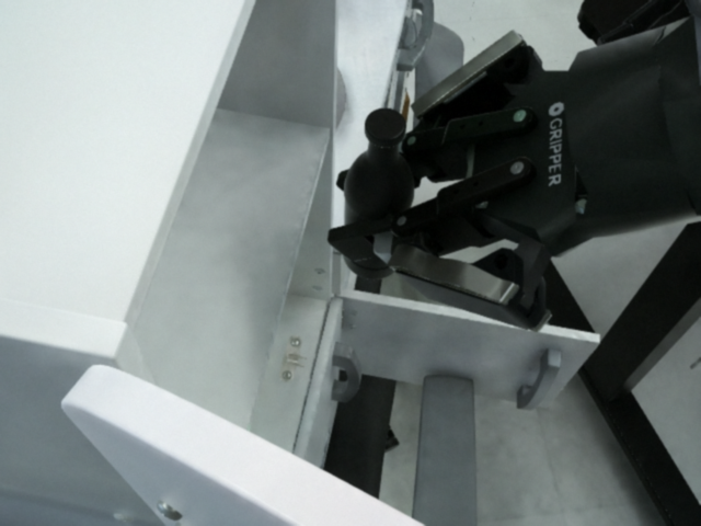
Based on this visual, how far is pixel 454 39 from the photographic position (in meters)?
1.070

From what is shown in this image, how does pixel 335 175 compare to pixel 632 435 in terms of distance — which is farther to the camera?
pixel 632 435

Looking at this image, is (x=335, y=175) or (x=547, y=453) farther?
(x=547, y=453)

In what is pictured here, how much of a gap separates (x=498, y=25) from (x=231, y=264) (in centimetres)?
171.7

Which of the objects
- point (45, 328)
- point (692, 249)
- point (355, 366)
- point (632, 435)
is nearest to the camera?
point (45, 328)

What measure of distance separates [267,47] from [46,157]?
0.837ft

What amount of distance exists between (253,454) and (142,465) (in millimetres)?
50

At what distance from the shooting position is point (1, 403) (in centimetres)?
23.2

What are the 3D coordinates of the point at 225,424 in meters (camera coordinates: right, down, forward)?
(-0.022, 0.028, 0.137)

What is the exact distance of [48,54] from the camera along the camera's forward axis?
0.220m

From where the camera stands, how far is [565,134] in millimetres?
311

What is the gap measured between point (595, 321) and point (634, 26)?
50.47 inches

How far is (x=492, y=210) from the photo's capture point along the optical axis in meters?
0.317

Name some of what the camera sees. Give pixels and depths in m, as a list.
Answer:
- black bottle (381, 170): 0.335 m

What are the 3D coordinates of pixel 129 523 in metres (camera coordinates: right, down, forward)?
(-0.110, 0.130, 0.395)

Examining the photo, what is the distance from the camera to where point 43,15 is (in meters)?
0.226

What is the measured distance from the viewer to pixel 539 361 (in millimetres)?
757

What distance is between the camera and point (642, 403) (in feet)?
4.911
